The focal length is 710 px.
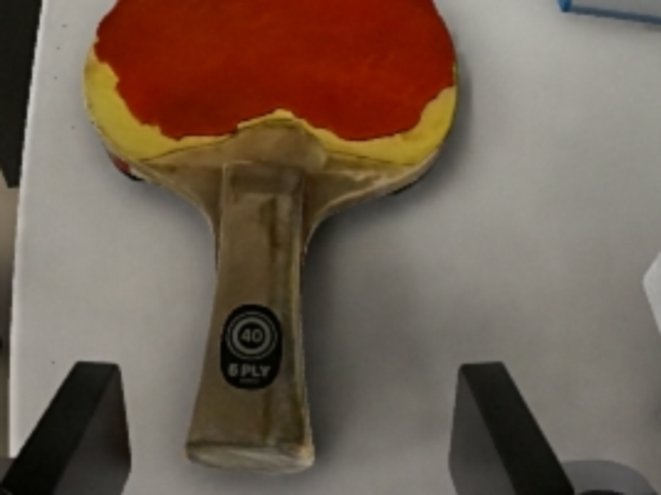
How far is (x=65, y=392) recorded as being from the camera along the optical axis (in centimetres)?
9.8

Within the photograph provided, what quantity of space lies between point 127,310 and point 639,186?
196 mm

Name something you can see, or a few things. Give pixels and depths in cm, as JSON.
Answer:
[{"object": "table tennis paddle", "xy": [320, 87], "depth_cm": 26.1}]

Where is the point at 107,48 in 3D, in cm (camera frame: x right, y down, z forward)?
(-8.9, -7.8, 26.5)

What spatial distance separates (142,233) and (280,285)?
62mm

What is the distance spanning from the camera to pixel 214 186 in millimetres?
232

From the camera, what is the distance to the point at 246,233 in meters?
0.21

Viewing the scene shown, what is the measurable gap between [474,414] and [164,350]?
13.2 cm

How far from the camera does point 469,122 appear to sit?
10.86 inches

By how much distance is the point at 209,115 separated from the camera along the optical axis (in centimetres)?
24.7

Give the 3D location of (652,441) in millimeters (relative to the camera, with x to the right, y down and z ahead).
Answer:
(101, 64, 205)

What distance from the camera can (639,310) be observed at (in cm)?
23.2

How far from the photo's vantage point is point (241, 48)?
271mm

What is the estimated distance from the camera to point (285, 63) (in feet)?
0.88

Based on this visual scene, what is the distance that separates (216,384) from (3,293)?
1.12m
